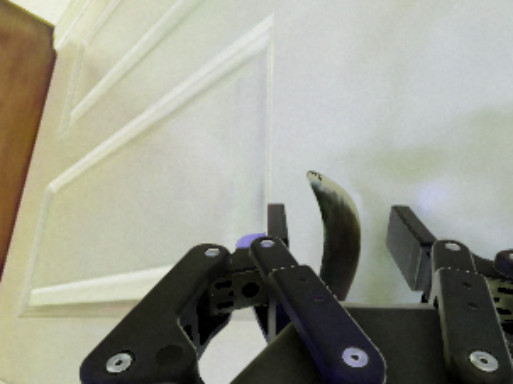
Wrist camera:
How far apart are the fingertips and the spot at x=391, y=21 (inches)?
5.3 inches.
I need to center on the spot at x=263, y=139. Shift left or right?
Left.
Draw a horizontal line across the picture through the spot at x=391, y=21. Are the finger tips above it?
No.
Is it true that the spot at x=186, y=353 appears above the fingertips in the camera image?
No.
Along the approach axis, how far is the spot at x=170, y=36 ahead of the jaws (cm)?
34.3 centimeters.
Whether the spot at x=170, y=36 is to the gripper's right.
No.
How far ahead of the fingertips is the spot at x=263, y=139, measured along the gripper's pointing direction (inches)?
5.3 inches.
